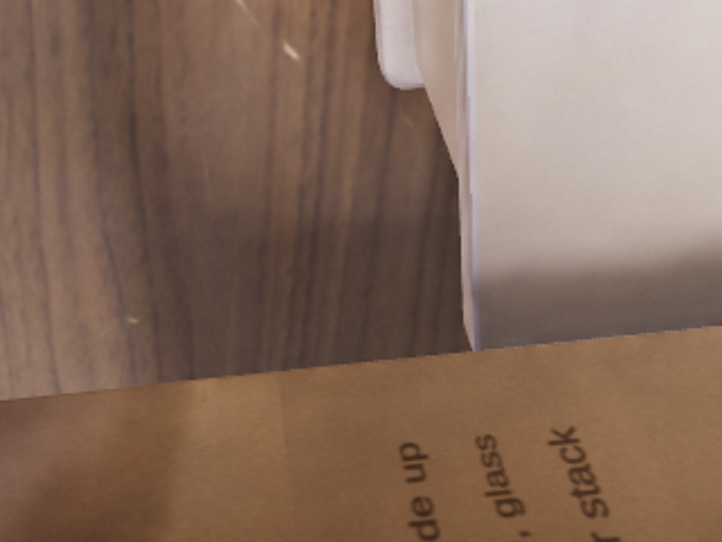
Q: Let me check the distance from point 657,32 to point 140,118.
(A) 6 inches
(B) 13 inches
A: A
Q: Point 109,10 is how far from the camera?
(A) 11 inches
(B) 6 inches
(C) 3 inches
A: A
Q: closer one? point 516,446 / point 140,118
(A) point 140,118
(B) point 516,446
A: B
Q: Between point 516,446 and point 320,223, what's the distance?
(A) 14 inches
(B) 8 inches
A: B
